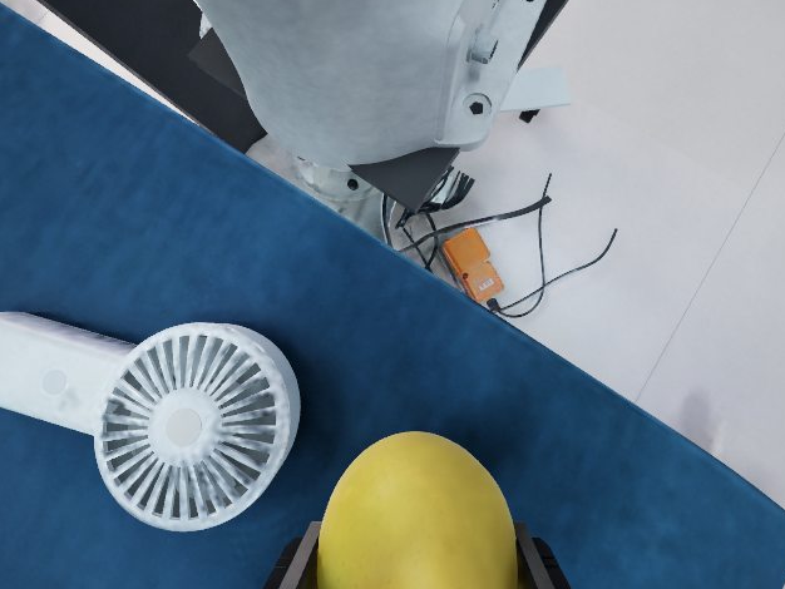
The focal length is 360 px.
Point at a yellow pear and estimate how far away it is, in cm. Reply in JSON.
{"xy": [391, 559], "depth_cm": 10.6}
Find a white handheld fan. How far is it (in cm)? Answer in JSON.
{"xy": [194, 454], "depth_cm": 16.5}
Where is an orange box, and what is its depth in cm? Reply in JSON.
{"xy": [473, 250], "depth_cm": 86.4}
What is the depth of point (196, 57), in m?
0.22
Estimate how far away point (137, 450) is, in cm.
17.9
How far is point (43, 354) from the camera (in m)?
0.18
